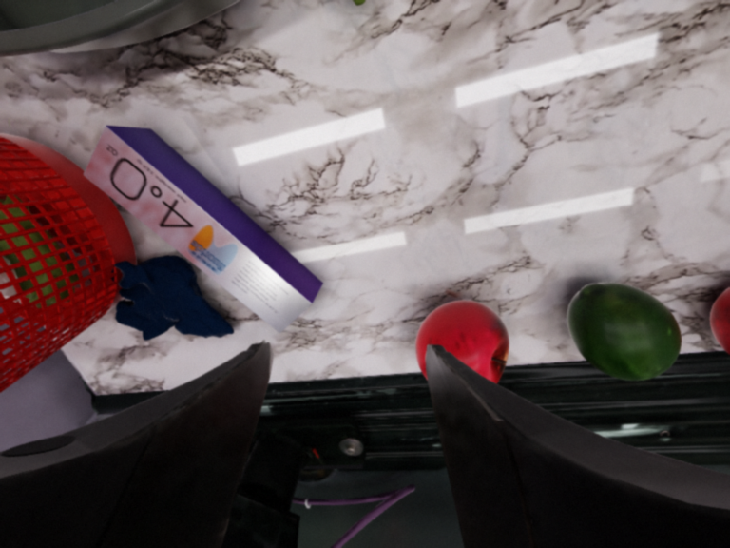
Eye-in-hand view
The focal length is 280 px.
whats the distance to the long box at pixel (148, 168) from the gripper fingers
I estimate 198 millimetres.
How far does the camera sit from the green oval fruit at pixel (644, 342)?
It's about 193 millimetres away.
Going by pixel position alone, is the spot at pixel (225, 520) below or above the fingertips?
In the photo, the spot at pixel (225, 520) is below the fingertips.
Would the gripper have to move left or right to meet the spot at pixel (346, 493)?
left
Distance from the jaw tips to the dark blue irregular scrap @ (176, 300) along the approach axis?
111 millimetres more.
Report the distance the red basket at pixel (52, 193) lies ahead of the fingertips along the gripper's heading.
Still 169 millimetres.
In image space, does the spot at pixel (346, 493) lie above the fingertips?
No.
